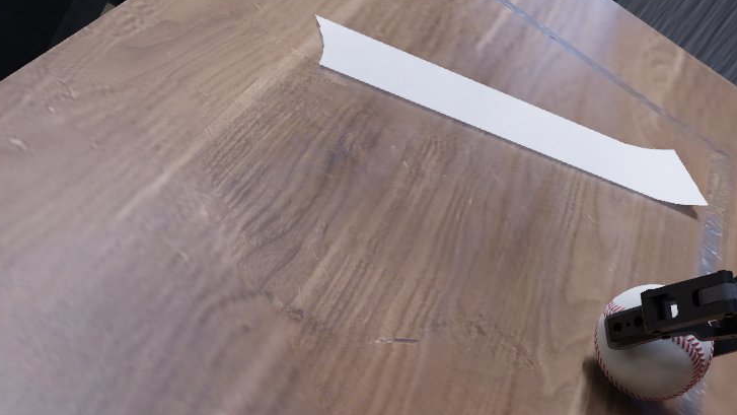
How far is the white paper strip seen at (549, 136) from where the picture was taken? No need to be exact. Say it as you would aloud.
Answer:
One hundred thirty-three centimetres.
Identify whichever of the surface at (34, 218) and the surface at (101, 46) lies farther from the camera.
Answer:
The surface at (101, 46).
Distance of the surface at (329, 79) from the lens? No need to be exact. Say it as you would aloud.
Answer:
One hundred nineteen centimetres.
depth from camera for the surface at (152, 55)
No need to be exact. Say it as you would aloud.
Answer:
One hundred six centimetres.
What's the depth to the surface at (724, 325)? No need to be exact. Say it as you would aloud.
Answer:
Ninety-eight centimetres.
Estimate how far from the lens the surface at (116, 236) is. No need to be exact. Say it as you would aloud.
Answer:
Eighty-eight centimetres.
